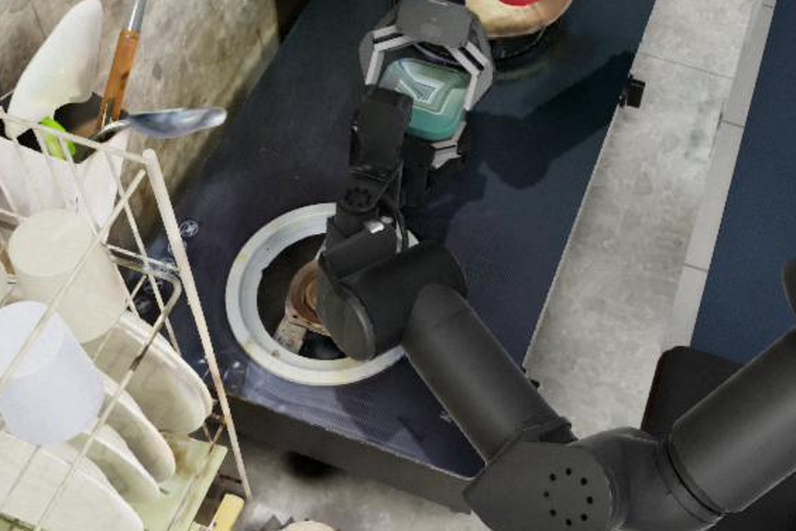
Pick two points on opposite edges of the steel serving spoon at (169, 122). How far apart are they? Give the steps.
True span: about 10.7 cm
Opposite edges: (94, 131), (225, 117)
Span in pixels = sqrt((225 - 94)^2 + (131 - 117)^2) = 132 px
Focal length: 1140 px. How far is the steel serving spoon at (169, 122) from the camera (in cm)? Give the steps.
Depth = focal length * true span / span in pixels = 1140 * 10.7 / 132 = 92.4 cm
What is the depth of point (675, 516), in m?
0.901
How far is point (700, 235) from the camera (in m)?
2.383
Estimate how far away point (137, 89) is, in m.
1.183
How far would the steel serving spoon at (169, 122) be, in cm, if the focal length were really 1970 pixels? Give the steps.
Depth = focal length * true span / span in pixels = 1970 * 10.7 / 132 = 159.7 cm
